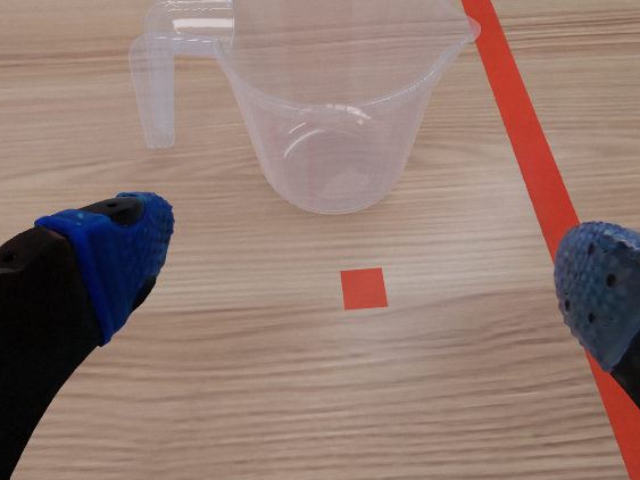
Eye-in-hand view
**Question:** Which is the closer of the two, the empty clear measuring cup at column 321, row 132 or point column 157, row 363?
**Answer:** empty clear measuring cup at column 321, row 132

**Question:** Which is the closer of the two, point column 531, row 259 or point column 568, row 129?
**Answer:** point column 531, row 259

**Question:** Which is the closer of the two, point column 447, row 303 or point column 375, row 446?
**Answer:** point column 375, row 446

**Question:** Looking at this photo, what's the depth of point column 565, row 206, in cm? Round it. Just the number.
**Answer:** 25

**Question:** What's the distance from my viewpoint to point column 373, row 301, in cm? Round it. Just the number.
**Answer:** 22

